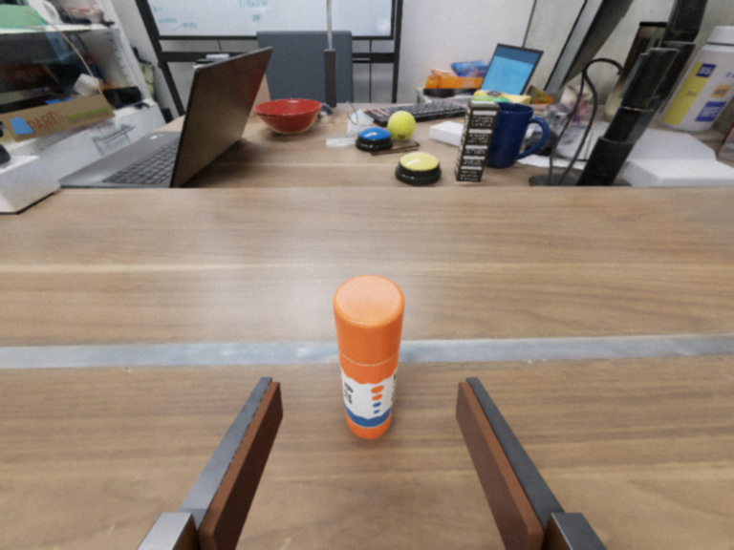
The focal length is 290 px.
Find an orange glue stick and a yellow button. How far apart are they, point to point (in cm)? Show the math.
Orange glue stick: pixel (371, 388), depth ≈ 12.9 cm
Yellow button: pixel (417, 168), depth ≈ 51.7 cm
Difference in the image plane ≈ 25.2 cm
Depth difference = 51.7 - 12.9 = 38.8 cm
Total distance = √(difference in the image plane² + depth difference²) = √(25.2² + 38.8²) = 46.3 cm
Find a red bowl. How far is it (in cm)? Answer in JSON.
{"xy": [278, 111], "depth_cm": 80.8}
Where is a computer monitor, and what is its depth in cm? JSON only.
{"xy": [585, 27], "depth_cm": 50.6}
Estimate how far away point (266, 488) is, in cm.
15.2
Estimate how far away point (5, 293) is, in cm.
25.8
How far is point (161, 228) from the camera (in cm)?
33.5
